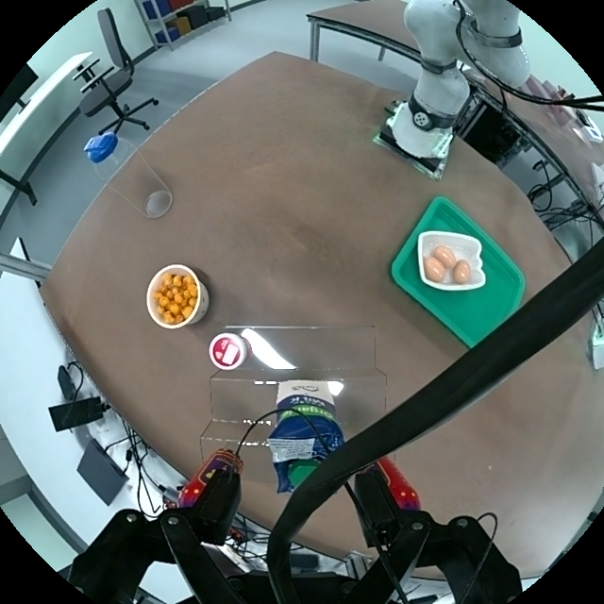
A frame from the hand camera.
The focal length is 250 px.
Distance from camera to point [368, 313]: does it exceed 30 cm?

Yes

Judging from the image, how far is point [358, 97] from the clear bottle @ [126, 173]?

66.4 cm

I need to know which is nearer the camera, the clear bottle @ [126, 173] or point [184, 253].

The clear bottle @ [126, 173]

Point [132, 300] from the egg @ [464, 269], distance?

72.9 cm

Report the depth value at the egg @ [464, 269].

44.5 cm

